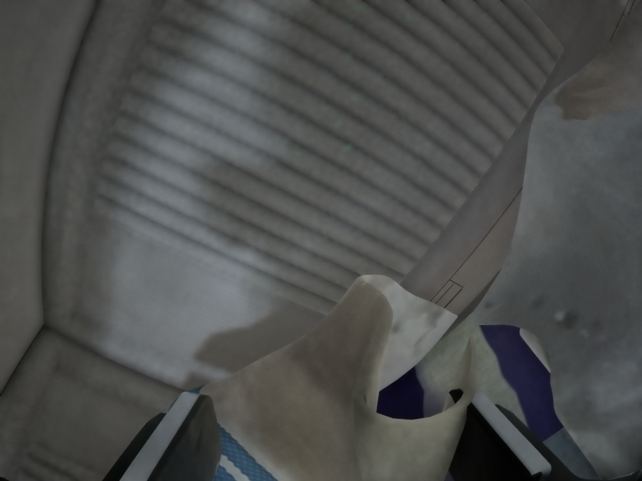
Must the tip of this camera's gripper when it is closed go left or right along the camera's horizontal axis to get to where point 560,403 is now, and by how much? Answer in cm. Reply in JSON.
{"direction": "right", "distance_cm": 6.3}

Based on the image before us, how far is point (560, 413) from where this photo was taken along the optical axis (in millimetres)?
63

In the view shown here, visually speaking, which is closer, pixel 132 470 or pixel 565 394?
pixel 132 470

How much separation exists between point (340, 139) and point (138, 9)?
111 mm

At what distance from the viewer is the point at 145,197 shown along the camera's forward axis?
14.4 centimetres

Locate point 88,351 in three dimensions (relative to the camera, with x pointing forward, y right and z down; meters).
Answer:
(0.187, -0.173, 0.083)

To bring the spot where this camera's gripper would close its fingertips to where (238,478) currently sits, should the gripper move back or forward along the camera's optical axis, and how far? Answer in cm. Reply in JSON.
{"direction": "forward", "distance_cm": 3.4}

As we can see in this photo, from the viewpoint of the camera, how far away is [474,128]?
0.137m

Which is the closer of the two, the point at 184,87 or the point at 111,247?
the point at 184,87

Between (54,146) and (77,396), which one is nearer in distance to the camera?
(54,146)

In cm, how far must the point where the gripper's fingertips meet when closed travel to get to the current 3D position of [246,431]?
6.6

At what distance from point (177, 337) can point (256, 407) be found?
0.100m

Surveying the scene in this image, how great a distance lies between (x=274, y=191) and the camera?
0.148 meters

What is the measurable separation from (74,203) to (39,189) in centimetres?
2.2

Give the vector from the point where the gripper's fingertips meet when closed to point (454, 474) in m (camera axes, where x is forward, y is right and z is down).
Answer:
(-0.016, 0.029, 0.012)

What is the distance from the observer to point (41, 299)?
0.163 meters

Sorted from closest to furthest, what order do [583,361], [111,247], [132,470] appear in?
1. [132,470]
2. [583,361]
3. [111,247]

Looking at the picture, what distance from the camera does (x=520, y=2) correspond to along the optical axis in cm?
10.4

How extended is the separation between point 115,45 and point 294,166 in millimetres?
102

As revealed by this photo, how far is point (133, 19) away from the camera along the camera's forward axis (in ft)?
0.325

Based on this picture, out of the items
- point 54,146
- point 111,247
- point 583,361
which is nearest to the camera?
point 583,361

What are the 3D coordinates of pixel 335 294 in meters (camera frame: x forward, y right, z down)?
(0.180, 0.008, 0.030)

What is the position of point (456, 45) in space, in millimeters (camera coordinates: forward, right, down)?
(118, 61, -88)

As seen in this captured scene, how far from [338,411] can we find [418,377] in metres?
0.095

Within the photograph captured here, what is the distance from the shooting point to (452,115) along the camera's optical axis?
0.440ft

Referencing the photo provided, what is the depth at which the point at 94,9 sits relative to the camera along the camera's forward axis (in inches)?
3.53

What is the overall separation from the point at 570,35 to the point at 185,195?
22.3 centimetres
